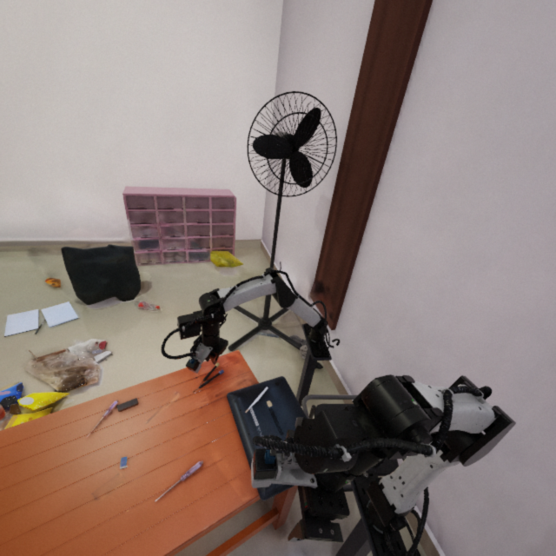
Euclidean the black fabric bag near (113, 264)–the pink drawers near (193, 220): 76 centimetres.
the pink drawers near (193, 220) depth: 236 centimetres.
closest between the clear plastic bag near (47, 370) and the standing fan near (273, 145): The standing fan.
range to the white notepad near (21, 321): 169 centimetres.
